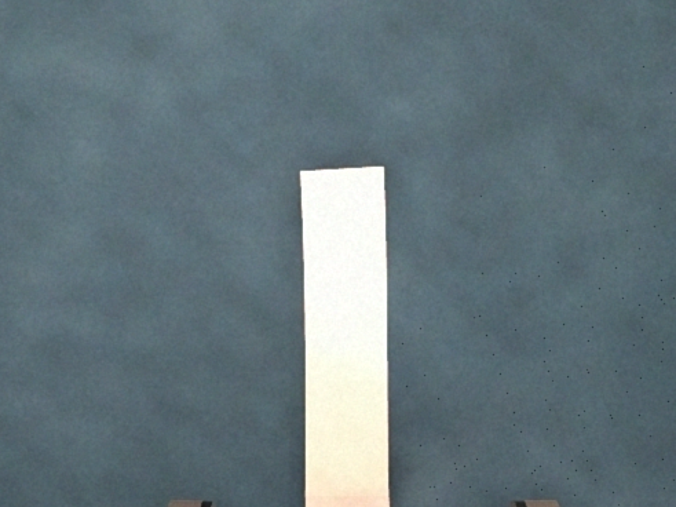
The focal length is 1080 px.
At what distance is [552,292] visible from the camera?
7.83 inches

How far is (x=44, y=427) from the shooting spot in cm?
19.8

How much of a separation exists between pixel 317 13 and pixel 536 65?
0.04m

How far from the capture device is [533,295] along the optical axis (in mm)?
199

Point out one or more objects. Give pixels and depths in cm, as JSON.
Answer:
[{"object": "small pink strip", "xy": [346, 499], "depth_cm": 19.3}]

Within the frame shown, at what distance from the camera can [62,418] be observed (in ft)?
0.65

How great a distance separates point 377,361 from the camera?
198mm

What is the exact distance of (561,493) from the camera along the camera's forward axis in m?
0.20

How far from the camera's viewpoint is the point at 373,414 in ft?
0.65

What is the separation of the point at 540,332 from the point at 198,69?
0.258 ft

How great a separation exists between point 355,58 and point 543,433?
77 mm

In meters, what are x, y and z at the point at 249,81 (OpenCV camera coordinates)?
(-0.016, -0.031, 0.196)

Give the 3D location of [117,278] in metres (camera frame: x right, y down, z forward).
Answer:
(-0.040, 0.005, 0.197)

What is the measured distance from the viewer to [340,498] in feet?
0.64

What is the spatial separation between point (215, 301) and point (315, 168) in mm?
30
